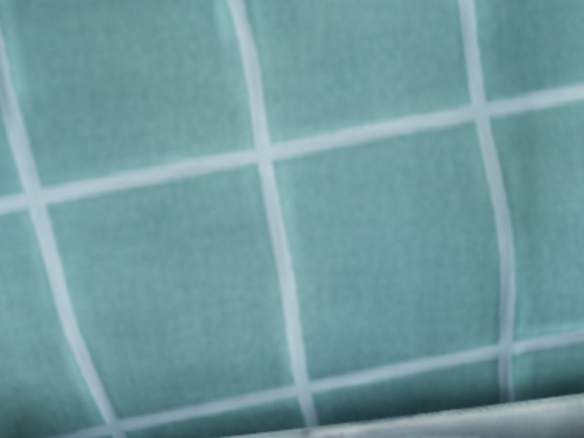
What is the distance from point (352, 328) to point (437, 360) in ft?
0.06

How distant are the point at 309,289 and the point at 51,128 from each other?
5.3 cm

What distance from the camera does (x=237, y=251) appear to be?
0.13 m

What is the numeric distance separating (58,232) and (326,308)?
50mm

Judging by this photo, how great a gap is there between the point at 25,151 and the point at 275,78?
4.4cm

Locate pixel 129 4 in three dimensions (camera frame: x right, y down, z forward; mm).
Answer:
(-26, -34, 118)

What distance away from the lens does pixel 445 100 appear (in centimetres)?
12.7

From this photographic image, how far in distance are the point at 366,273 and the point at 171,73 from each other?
5.0cm

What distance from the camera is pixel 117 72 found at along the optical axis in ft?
0.40

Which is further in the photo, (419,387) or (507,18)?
(419,387)

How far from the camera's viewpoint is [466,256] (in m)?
0.14

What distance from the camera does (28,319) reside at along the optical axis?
0.439 ft

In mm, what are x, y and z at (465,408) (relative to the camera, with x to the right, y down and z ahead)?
(34, 37, 143)

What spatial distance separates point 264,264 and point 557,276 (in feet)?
0.18

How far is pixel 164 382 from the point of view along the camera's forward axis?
0.14m

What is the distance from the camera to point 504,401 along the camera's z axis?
0.15 meters

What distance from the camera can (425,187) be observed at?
5.16 inches

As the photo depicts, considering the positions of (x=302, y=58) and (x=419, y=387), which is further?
(x=419, y=387)

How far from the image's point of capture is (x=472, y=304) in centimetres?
13.9

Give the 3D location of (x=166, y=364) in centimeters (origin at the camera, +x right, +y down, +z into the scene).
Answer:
(-2.3, 2.7, 13.9)
